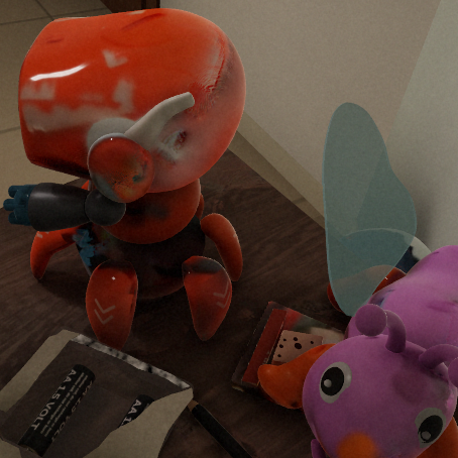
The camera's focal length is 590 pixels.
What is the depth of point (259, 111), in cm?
166.1
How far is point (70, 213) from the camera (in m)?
0.266
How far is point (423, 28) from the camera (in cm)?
111.5
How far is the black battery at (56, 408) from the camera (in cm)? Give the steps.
True size ≈ 1.3 cm
Opposite edges: (47, 402), (69, 417)
Size in the image = sqrt((69 - 47)^2 + (417 - 402)^2) = 27 px
Distance = focal length * true size / size in the image = 590 * 1.3 / 27 = 28.4 cm
